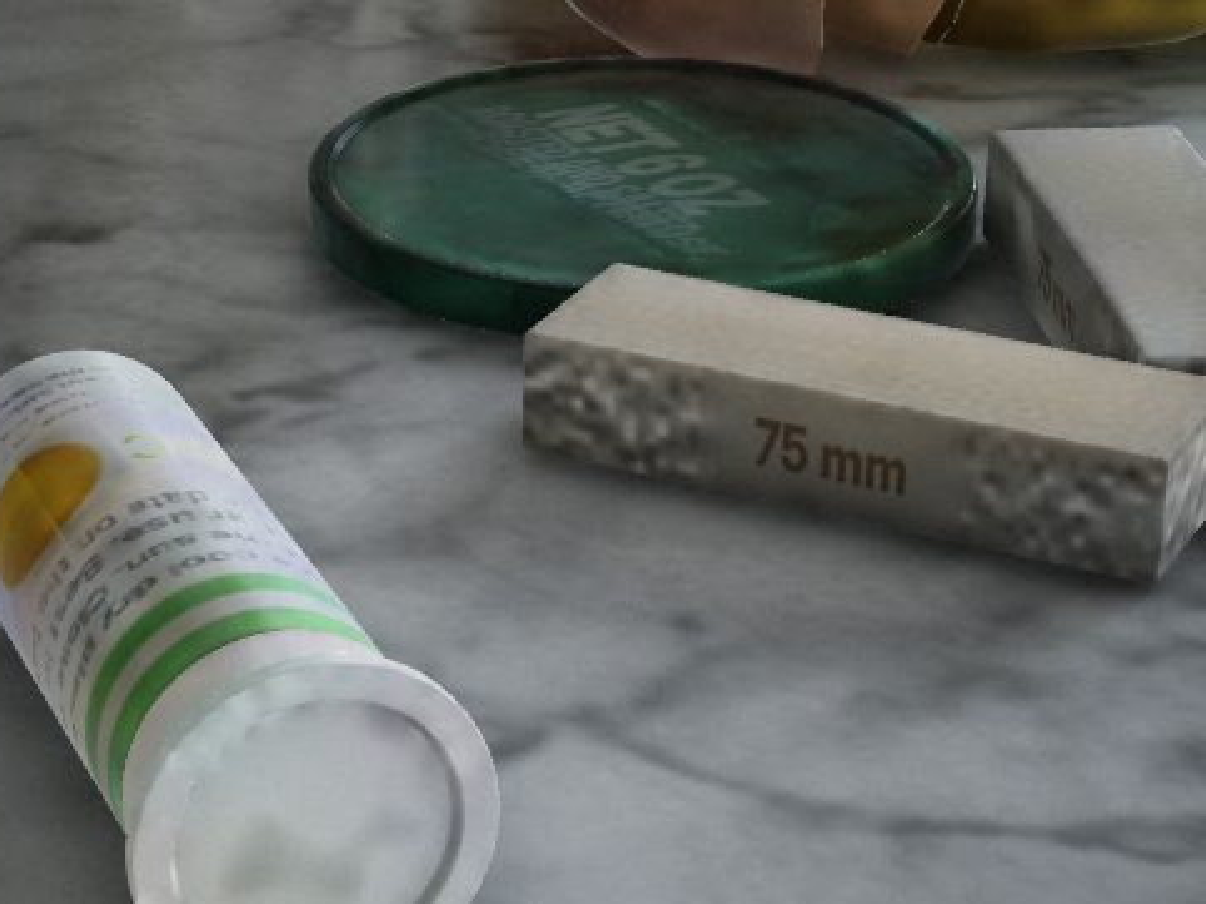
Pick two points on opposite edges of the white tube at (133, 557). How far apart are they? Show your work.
Real span ≈ 2.7 cm
Edge pixels: (12, 641), (244, 481)
Span in pixels = √((244 − 12)² + (641 − 481)²) = 282 px
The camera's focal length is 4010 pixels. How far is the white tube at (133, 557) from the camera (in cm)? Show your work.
Depth = focal length × real span / span in pixels = 4010 × 2.7 / 282 = 38.4 cm
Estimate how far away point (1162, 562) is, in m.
0.43
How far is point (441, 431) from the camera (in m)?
0.46
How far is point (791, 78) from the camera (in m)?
0.55
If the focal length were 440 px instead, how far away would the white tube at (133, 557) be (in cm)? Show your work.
Depth = focal length × real span / span in pixels = 440 × 2.7 / 282 = 4.2 cm
